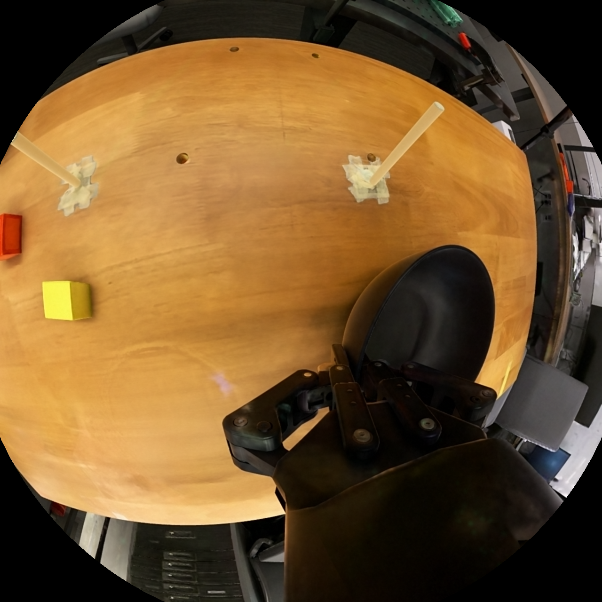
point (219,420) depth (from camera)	0.178 meters.
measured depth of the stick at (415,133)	0.104 meters.
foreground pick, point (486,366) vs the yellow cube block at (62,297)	The yellow cube block at (62,297).
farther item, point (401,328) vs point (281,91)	Point (401,328).
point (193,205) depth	0.141 meters.
